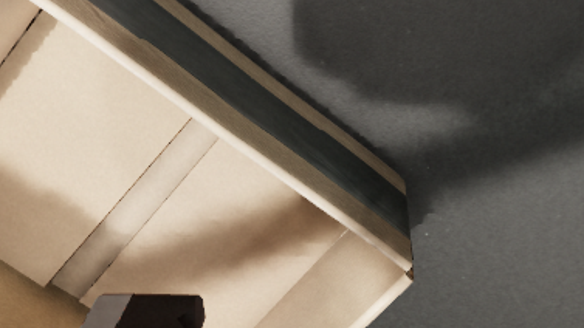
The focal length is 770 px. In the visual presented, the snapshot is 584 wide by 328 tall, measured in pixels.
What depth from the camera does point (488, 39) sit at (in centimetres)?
40.1

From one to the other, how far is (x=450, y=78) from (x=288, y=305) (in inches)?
6.45

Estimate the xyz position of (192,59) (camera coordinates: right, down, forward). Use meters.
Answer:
(-0.045, -0.048, 0.359)

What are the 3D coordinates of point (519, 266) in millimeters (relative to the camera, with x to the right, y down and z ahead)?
(140, 64, 462)

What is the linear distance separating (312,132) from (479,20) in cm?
10.7

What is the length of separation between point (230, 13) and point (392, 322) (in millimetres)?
220

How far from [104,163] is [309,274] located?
5.25 inches

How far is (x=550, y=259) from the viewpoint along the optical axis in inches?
18.03

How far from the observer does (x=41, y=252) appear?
0.463 metres

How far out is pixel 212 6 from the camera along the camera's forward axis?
407 mm

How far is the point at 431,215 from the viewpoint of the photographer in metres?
0.451

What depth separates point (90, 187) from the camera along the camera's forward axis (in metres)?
0.444

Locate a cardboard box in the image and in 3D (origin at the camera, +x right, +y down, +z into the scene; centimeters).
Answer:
(228, 184), at (-3.5, 1.2, 43.8)

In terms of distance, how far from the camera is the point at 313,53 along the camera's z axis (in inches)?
16.26

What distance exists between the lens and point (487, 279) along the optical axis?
1.536 feet
